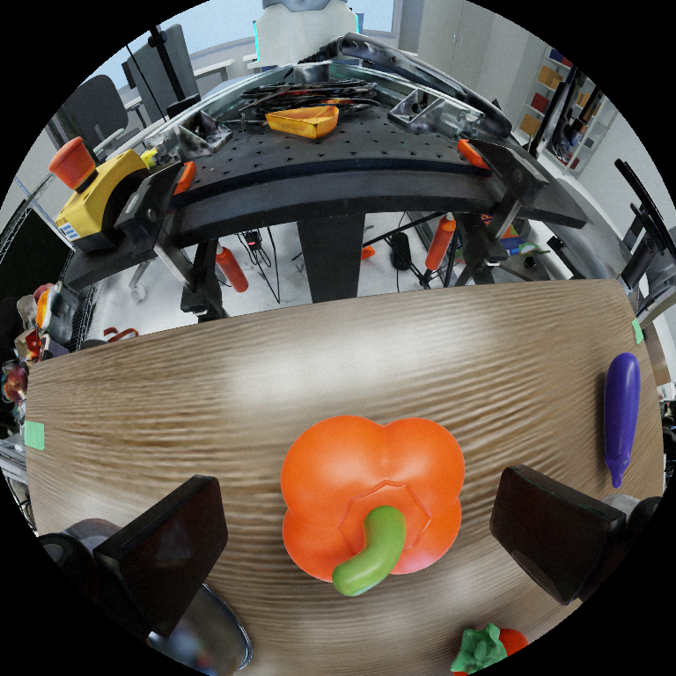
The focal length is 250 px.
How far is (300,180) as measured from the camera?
0.518 ft

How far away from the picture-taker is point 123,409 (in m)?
0.101

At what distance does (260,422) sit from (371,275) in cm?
92.4

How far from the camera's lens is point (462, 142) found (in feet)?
0.521

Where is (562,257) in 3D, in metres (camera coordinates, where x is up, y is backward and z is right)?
(0.245, -0.509, 0.683)

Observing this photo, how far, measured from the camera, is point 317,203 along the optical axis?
14.8 cm

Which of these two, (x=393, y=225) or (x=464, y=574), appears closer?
(x=464, y=574)

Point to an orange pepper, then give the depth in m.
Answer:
(345,478), 0.043 m

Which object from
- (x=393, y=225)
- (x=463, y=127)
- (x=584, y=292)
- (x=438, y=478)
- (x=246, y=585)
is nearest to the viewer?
(x=438, y=478)

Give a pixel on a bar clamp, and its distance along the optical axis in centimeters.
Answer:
[142,231], 10.4 centimeters

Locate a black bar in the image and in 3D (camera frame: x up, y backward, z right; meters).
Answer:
(503, 129), at (0.294, -0.206, 0.234)

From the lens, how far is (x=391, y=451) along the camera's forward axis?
0.155ft

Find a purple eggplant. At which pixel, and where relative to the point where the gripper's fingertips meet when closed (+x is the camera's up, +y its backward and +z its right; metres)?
(613, 397), offset (0.007, -0.027, 0.165)

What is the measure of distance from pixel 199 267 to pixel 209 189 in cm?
7.0

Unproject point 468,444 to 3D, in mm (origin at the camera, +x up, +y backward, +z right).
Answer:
(-49, -97, 60)

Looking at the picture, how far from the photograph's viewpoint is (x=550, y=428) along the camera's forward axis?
0.096 m

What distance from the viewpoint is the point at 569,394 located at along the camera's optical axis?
4.03 inches

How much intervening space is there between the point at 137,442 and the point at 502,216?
29.4 centimetres

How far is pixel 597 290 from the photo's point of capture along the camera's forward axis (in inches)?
5.20

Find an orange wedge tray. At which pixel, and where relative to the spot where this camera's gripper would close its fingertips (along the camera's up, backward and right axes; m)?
(304, 120), offset (0.260, -0.122, -0.041)

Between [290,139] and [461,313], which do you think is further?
[290,139]

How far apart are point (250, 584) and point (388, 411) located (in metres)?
0.111

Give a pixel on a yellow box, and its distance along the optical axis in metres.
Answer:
(121,175), 0.119 metres
